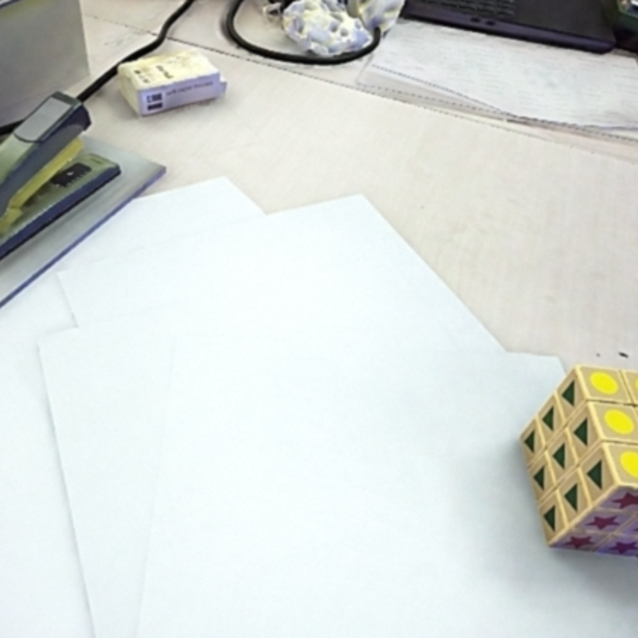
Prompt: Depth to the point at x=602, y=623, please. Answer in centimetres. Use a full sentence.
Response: The camera is separated from the point at x=602, y=623 by 24.4 centimeters.

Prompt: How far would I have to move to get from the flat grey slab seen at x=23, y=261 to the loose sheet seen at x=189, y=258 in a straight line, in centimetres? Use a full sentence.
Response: Going straight from the flat grey slab seen at x=23, y=261 to the loose sheet seen at x=189, y=258 covers 9.5 centimeters.

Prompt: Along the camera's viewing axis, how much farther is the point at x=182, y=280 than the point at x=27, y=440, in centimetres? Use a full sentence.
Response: Relative to the camera, the point at x=182, y=280 is deeper than the point at x=27, y=440 by 8.1 centimeters.

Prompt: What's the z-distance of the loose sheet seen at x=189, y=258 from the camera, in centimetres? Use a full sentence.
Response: The picture puts the loose sheet seen at x=189, y=258 at a depth of 35.6 centimeters.

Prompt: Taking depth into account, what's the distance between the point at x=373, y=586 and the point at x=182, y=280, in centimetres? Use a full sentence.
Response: A straight line from the point at x=373, y=586 to the point at x=182, y=280 would be 19.3 centimeters long.

